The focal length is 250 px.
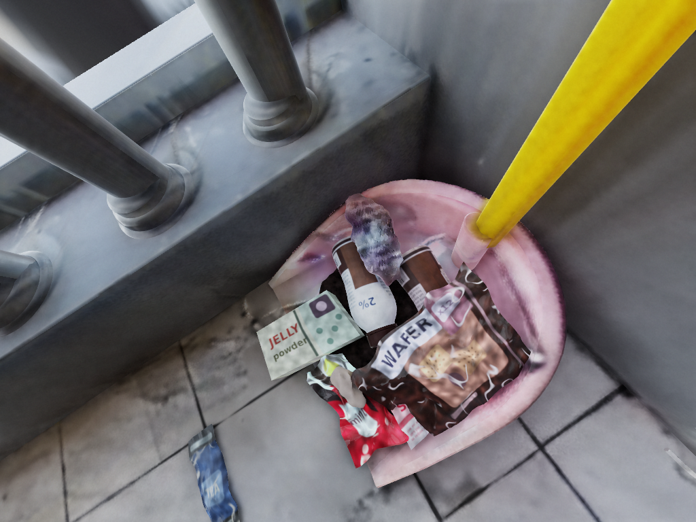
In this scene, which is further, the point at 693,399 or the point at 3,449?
the point at 3,449

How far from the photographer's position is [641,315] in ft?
0.637

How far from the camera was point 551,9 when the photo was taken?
13.4 cm

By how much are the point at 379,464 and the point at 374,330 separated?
0.145 metres

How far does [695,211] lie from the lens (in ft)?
0.433

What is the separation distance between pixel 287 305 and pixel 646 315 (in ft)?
1.158

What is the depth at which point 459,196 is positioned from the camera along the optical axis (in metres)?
0.261

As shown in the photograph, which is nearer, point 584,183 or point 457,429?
point 584,183

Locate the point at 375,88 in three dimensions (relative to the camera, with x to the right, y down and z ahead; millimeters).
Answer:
(27, -166, 241)

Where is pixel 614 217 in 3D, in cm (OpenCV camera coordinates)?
(18.0, -2.9, 16.9)

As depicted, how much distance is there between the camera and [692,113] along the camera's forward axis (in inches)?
4.46

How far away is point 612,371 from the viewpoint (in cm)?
26.0

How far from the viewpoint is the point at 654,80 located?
0.384 ft

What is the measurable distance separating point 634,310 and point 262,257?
359 millimetres

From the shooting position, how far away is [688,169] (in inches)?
4.92

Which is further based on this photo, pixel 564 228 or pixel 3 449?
pixel 3 449

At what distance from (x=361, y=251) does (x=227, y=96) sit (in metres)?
0.226
